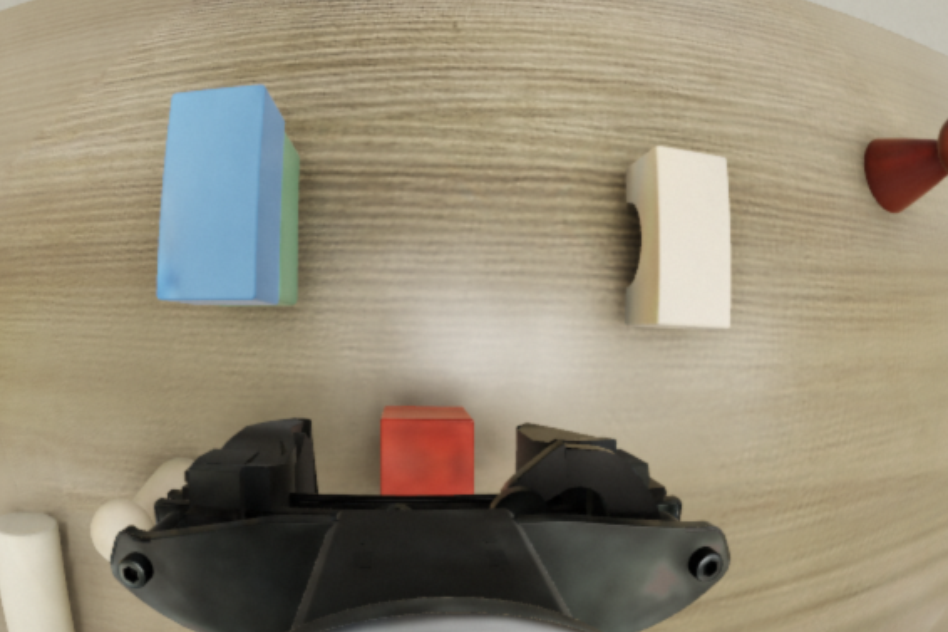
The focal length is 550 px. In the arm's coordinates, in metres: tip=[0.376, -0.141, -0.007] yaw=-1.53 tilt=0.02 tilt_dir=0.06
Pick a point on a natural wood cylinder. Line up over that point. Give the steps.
Natural wood cylinder: pixel (34, 627)
Where the gripper would land: (413, 449)
Error right in the image ~ -0.152 m
Error up in the image ~ -0.086 m
Image right, in the arm's axes = (cos(yaw), sin(yaw)) = (cos(-1.53), sin(-1.53)) = (0.041, -0.999)
Image up, in the arm's axes = (-sin(yaw), cos(yaw)) = (0.999, 0.041)
Move = error right * image right + error up * image up = -0.152 * (0.041, -0.999) + (-0.086) * (0.999, 0.041) = (-0.092, 0.148) m
New position = tip + move = (0.376, -0.141) + (-0.092, 0.148) = (0.284, 0.007) m
Length of the move = sqrt((-0.092)**2 + 0.148**2) = 0.174 m
Lined up before the move (within 0.02 m)? 0.174 >= 0.02, so no
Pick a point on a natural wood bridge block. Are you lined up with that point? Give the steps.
Natural wood bridge block: pixel (674, 295)
Where the gripper would land: (413, 449)
Error right in the image ~ 0.085 m
Error up in the image ~ 0.047 m
Image right, in the arm's axes = (cos(yaw), sin(yaw)) = (cos(-1.53), sin(-1.53)) = (0.041, -0.999)
Image up, in the arm's axes = (-sin(yaw), cos(yaw)) = (0.999, 0.041)
Move = error right * image right + error up * image up = 0.085 * (0.041, -0.999) + 0.047 * (0.999, 0.041) = (0.050, -0.083) m
New position = tip + move = (0.376, -0.141) + (0.050, -0.083) = (0.426, -0.224) m
Length of the move = sqrt(0.050**2 + (-0.083)**2) = 0.097 m
Lined up (within 0.02 m)? 0.097 >= 0.02, so no
